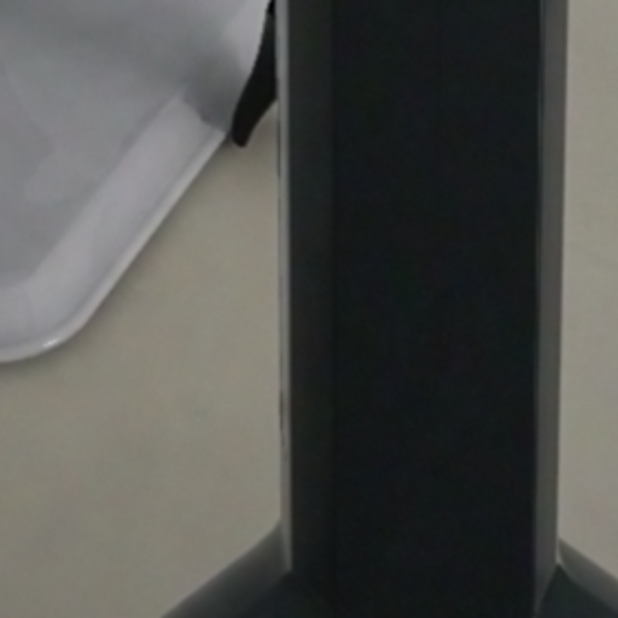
Q: Please report the distance between the lens and point (435,45). (Unit: metres)
A: ~0.368m
Q: How much is the distance from point (555,175) to point (504,76)? (Unit: metres)
A: ~0.020m
Q: Can you tell how far point (555,175) is from the camera? (Unit: metres)
A: ~0.382m
Q: depth from camera for point (504,76)
(Unit: metres)
A: ~0.370m
Q: Need depth of point (332,400) from the camera. (Unit: metres)
A: ~0.383m
Q: From where this photo was taken, how far away is point (391,45)? (Unit: metres)
A: ~0.368m
Q: Work out how far point (332,400) is from point (391,45). (Unit: metres)
A: ~0.053m
